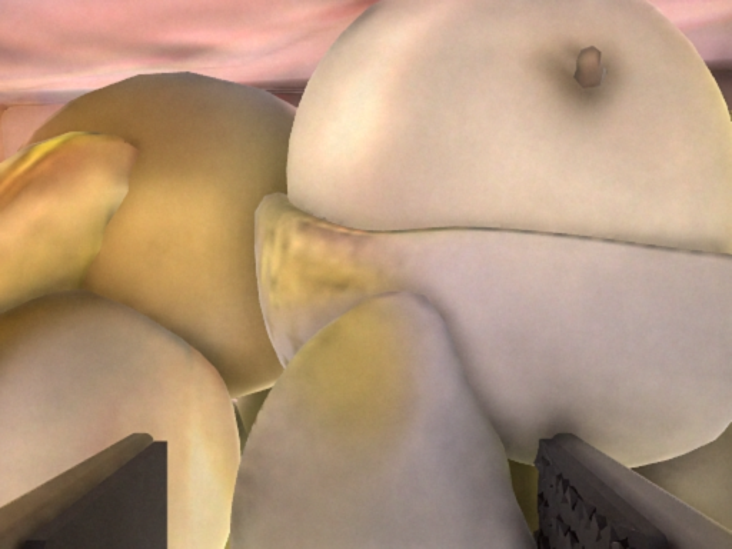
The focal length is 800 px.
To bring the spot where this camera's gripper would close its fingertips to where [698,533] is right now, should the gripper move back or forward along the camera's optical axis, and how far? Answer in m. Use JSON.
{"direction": "back", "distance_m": 0.051}

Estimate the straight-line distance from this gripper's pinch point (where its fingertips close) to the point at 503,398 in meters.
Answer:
0.030

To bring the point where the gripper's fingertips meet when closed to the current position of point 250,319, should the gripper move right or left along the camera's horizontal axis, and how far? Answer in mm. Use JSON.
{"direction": "left", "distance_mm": 23}

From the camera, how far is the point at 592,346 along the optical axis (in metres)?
0.123

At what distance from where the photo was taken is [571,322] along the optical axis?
124mm

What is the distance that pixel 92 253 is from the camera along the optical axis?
16.7 centimetres

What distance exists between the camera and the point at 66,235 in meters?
0.162

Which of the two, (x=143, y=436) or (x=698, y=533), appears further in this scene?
(x=143, y=436)

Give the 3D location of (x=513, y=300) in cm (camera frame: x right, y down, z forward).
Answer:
(2.3, 0.4, 12.7)

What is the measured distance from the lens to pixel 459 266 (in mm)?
129

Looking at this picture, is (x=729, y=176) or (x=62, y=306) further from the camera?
(x=62, y=306)

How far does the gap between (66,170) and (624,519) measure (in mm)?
125

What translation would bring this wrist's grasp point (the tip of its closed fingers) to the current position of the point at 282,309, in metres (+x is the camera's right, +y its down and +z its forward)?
(-0.013, -0.032, 0.022)

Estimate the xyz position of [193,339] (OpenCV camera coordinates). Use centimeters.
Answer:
(-3.8, 1.4, 17.5)

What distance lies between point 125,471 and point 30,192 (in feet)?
0.244

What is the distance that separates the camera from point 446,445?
0.121 meters

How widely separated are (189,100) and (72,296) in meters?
0.051

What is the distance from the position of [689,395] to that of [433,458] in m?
0.041

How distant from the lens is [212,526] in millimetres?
162

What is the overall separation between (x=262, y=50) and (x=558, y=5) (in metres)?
0.085

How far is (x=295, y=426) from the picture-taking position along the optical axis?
0.394ft

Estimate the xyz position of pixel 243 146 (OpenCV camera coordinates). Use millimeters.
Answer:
(-27, -28, 177)

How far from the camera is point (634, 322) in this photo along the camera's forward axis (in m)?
0.124

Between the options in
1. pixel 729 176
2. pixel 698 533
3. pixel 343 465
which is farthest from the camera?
pixel 729 176

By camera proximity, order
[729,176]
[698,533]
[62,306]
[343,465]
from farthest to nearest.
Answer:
[62,306]
[729,176]
[343,465]
[698,533]

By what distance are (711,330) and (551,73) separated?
0.162 ft

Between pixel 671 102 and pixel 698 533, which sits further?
pixel 671 102
